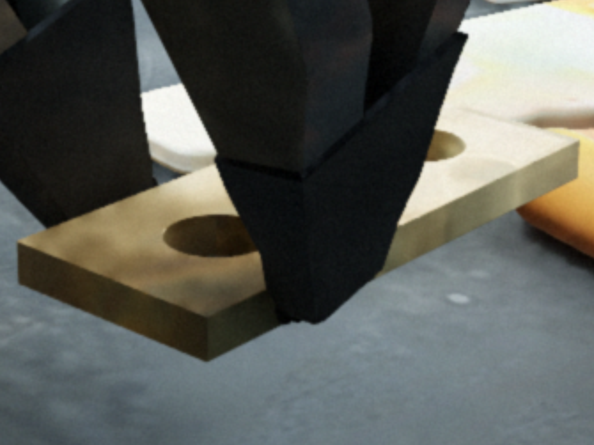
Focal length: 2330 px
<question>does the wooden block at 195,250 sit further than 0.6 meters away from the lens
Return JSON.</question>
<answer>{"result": false}</answer>
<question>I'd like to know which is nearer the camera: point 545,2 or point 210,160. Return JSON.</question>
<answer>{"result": "point 210,160"}</answer>
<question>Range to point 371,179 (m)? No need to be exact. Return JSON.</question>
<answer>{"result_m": 0.24}</answer>
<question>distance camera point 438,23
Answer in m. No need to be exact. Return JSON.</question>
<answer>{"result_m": 0.24}</answer>
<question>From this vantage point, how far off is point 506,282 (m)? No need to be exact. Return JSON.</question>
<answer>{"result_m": 0.43}</answer>
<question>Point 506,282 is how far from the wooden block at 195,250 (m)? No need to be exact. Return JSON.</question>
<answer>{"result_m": 0.17}</answer>
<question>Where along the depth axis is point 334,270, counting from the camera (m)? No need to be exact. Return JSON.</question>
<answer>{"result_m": 0.25}</answer>
